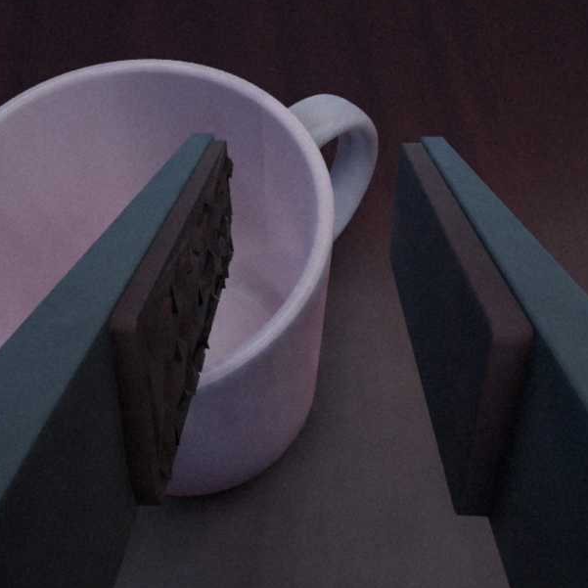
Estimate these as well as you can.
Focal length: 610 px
**Question:** I want to know how far the surface at (x=249, y=111) is from the camera.
**Answer:** I'd estimate 5.5 inches.

**Question:** Seen from the camera, which is farther off, the surface at (x=322, y=569) or the surface at (x=255, y=79)?
**Answer:** Looks like the surface at (x=255, y=79).

**Question:** which is deeper the surface at (x=316, y=486) or the surface at (x=199, y=27)
**Answer:** I think the surface at (x=199, y=27).

